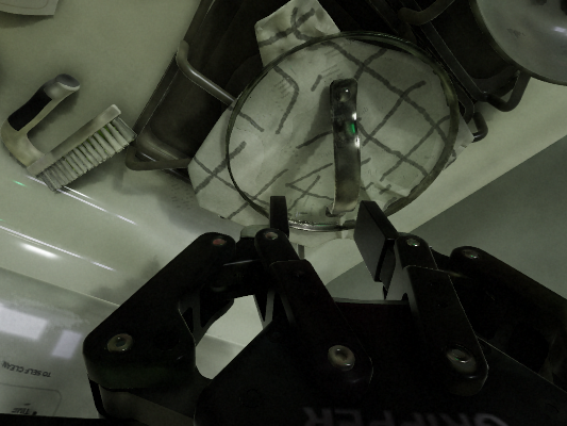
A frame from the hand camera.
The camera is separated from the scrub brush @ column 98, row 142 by 258 millimetres.
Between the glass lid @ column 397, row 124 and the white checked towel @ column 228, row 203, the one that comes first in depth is the glass lid.
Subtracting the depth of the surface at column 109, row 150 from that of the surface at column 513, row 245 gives 74 millimetres.
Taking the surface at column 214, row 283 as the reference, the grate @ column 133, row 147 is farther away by 172 millimetres.
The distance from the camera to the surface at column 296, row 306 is 83 millimetres.
